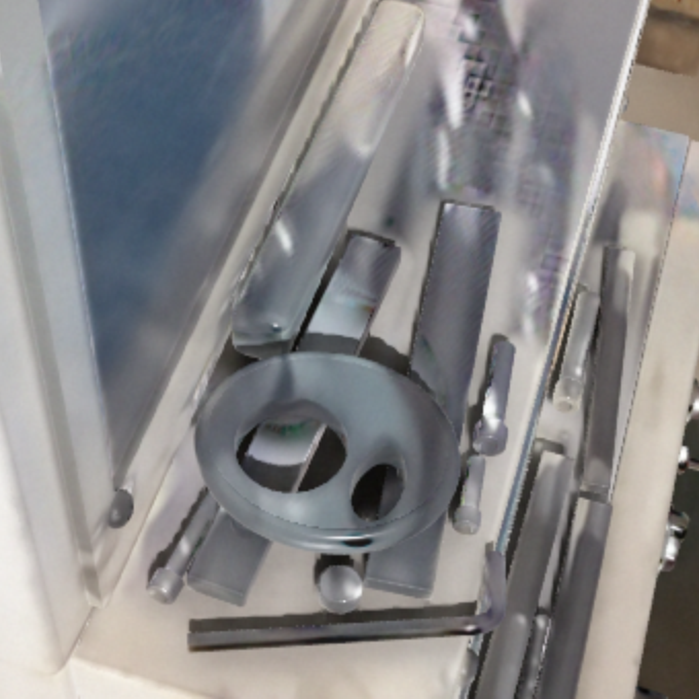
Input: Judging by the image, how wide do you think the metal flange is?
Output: Approximately 2.8 in.
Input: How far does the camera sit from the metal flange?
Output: Roughly 15.7 in from the viewpoint.
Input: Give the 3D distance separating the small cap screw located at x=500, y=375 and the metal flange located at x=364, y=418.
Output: approx 2.0 in
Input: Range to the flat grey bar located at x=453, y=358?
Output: About 17.0 in from the camera.
